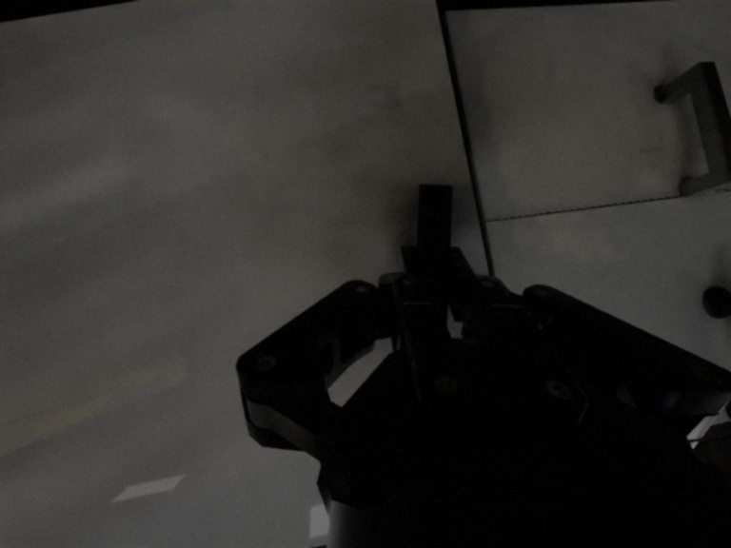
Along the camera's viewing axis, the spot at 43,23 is 8.2 in out.
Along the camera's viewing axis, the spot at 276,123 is 7.8 in out.
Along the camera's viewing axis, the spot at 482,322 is 4.5 in out.
